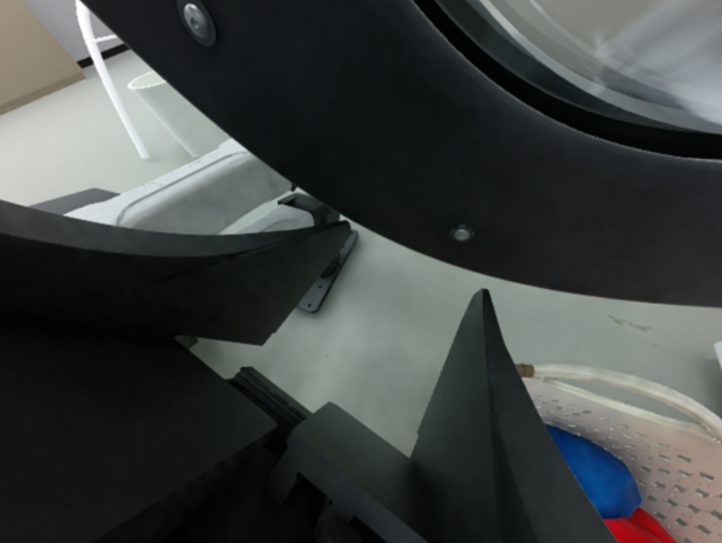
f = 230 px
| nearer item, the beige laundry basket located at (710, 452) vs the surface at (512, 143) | The surface at (512, 143) |
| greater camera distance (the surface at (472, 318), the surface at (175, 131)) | The surface at (175, 131) |
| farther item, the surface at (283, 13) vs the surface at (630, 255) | The surface at (630, 255) |
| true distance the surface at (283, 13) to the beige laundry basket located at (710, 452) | 350 millimeters |
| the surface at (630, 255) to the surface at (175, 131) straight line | 1074 millimeters |
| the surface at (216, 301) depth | 72 millimeters |
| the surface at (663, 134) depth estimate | 73 millimeters |
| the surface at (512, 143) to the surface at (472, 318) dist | 64 millimeters |
